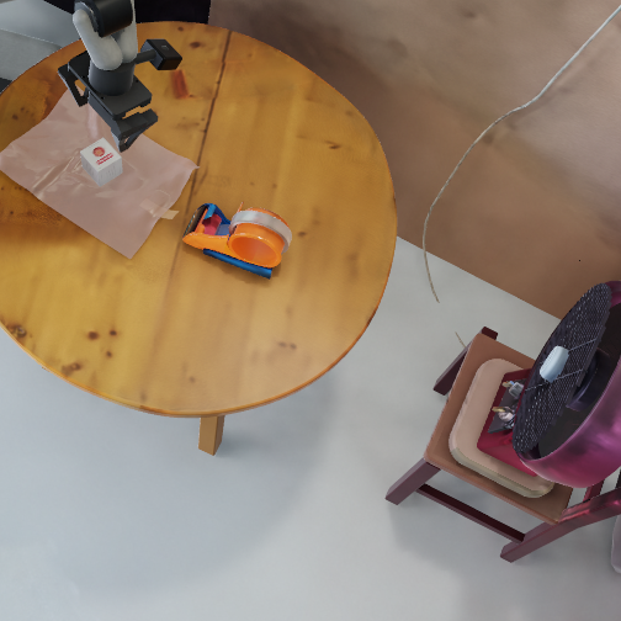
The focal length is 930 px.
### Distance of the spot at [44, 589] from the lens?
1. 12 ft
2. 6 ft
2. 6 ft

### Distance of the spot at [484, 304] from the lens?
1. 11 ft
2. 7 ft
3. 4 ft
2. 7 ft

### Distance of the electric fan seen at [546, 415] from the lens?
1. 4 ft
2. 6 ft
1. 4 ft

